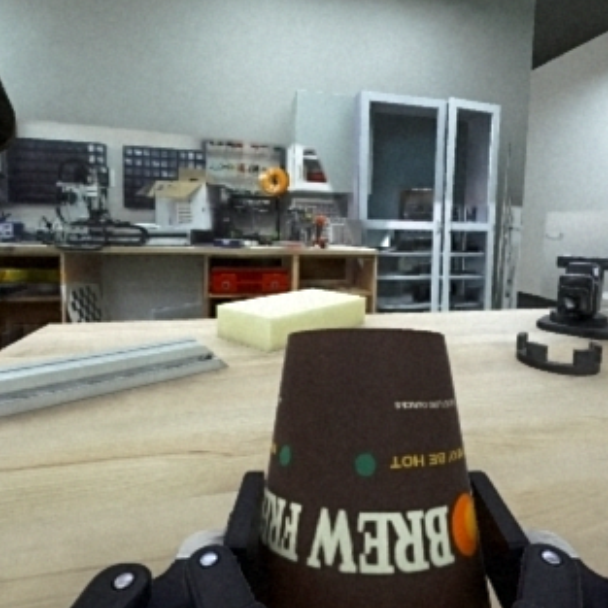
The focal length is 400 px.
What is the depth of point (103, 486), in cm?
27.6
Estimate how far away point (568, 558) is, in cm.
9.8
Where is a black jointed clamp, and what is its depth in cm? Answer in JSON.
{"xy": [581, 311], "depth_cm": 69.4}
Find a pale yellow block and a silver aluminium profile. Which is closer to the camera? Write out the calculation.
Pale yellow block: at (261, 315), depth ≈ 58.2 cm
Silver aluminium profile: at (127, 368), depth ≈ 43.3 cm
Compare the depths: 43.3 < 58.2
Answer: silver aluminium profile
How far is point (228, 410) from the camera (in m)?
0.393
